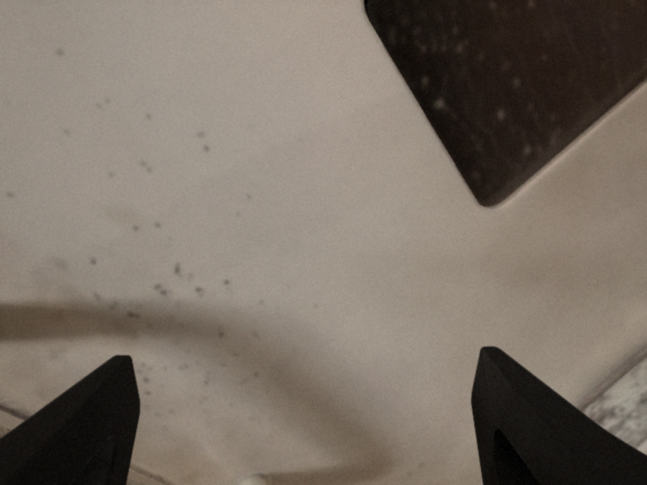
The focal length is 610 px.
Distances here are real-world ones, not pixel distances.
Euclidean the spot at pixel (x=107, y=296)–the spot at pixel (x=129, y=86): 2.3 inches
depth offset the spot at pixel (x=107, y=296) relative to the spot at pixel (x=107, y=375): 2.6 inches
depth reading for the spot at pixel (x=129, y=86): 5.6 inches
the spot at pixel (x=403, y=191) z-depth: 7.5 inches
the spot at pixel (x=645, y=274) depth value: 10.7 inches
camera-to-spot at pixel (x=528, y=154) distance: 8.2 inches
camera range to the spot at pixel (x=310, y=18): 5.9 inches
the spot at pixel (x=107, y=375) → the spot at pixel (x=528, y=154) length: 6.3 inches
